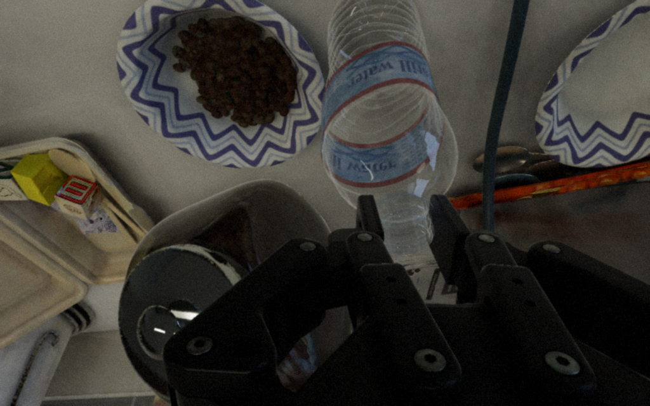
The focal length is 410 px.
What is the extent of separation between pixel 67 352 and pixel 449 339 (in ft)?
2.589

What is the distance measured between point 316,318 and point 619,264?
1.142ft

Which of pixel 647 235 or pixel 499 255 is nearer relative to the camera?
pixel 499 255

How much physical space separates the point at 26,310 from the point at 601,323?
0.595 m

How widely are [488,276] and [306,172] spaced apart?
31.5 cm

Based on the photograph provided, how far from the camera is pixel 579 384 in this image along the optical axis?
0.072 meters

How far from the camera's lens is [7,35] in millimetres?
305

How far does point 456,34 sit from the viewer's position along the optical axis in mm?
301

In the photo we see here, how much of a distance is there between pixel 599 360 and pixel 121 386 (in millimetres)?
709

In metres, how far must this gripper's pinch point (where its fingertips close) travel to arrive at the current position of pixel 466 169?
0.256

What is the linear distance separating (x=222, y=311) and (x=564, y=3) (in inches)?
12.38

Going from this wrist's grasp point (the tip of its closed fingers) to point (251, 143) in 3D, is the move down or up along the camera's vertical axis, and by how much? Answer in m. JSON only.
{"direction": "up", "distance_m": 0.058}

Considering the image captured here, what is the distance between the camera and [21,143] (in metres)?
0.341

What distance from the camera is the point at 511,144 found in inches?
14.97

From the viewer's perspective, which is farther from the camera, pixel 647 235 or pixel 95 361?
pixel 95 361

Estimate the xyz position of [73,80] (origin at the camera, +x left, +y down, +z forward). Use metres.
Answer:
(0.206, -0.100, 0.334)

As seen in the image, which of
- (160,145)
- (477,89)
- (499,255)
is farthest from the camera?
(160,145)

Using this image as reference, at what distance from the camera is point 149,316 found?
0.302 metres

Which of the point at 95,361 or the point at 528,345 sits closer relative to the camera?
the point at 528,345

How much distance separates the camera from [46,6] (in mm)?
289

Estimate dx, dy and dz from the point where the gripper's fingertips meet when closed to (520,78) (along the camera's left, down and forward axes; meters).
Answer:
(-0.125, -0.106, 0.152)

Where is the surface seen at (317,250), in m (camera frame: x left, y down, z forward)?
(0.002, 0.014, 0.123)

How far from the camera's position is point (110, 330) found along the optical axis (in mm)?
702

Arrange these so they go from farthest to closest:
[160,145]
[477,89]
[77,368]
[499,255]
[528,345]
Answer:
[77,368]
[160,145]
[477,89]
[499,255]
[528,345]

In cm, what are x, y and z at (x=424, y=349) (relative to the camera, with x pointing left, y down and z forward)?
(-1.9, 2.8, 7.8)

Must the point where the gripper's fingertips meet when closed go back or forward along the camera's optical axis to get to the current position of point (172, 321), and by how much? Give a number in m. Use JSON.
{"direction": "forward", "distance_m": 0.119}

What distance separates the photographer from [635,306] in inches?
4.04
